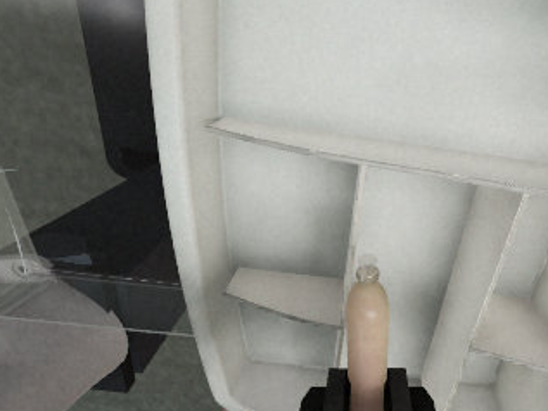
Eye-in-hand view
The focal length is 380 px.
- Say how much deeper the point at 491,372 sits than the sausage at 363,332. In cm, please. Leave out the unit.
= 7.8
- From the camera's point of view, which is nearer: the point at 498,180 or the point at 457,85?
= point at 498,180
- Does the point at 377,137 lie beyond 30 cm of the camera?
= No.
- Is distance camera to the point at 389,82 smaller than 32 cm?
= Yes.
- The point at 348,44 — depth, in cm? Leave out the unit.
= 13.3
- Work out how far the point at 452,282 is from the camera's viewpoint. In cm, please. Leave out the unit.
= 14.6
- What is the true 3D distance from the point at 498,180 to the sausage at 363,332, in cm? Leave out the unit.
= 5.9
